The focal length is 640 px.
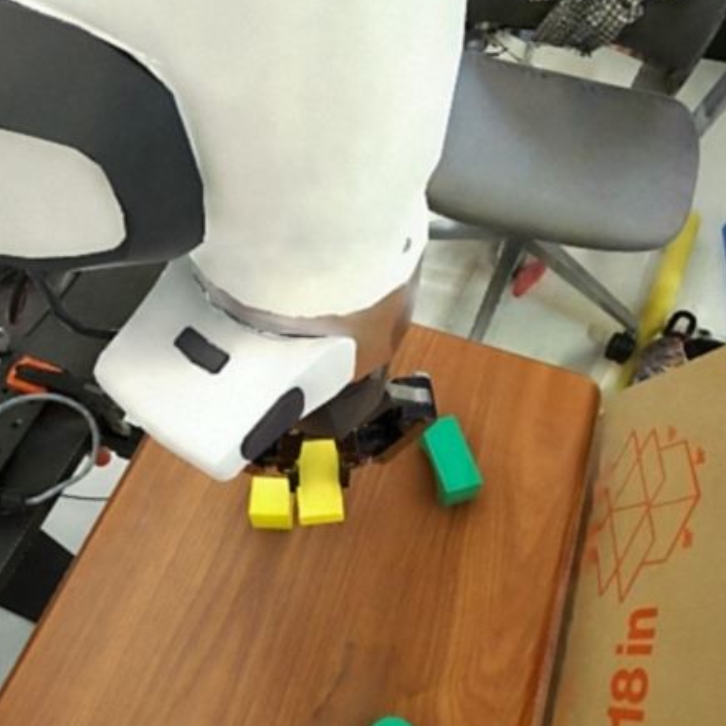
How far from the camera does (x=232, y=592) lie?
44.4cm

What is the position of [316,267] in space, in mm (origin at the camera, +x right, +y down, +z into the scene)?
(-14, -29, 204)

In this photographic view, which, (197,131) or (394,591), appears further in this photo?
(394,591)

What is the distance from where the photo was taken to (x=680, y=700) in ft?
1.205

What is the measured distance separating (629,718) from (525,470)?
7.43 inches

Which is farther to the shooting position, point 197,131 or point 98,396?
point 98,396

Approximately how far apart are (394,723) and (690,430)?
0.317 metres

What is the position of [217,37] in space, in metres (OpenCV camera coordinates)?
(-0.031, -0.069, 0.146)

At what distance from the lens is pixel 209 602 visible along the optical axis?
0.440 metres

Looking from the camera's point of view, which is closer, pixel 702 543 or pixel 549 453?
pixel 702 543

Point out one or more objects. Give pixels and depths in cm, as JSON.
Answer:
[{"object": "yellow cube building block", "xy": [270, 510], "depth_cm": 44.8}, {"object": "foam noodle", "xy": [659, 300], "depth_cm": 150.4}, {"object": "green arch block", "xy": [450, 442], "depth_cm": 48.2}, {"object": "grey chair", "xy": [563, 154], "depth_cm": 104.6}]

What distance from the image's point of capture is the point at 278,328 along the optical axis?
8.81 inches

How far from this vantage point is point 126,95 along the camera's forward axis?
0.152m

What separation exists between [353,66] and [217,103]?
3.3cm

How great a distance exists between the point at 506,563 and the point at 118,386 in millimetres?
333

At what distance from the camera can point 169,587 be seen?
1.460 ft

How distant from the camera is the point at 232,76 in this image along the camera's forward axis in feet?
0.499

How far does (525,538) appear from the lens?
473 millimetres
